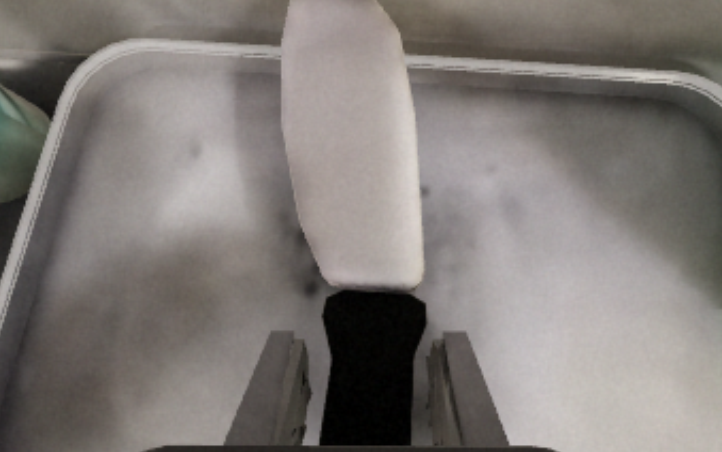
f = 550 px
Of the spot at pixel [94, 165] and the spot at pixel [288, 94], the one in front from the camera's view is the spot at pixel [288, 94].
The estimated depth of the spot at pixel [520, 308] from the camera is 0.14 m.
Between the spot at pixel [516, 139] and the spot at pixel [286, 133], the nearer to the camera turns out to be the spot at pixel [286, 133].
From the spot at pixel [520, 308] to the spot at pixel [288, 94] it is 0.08 m.
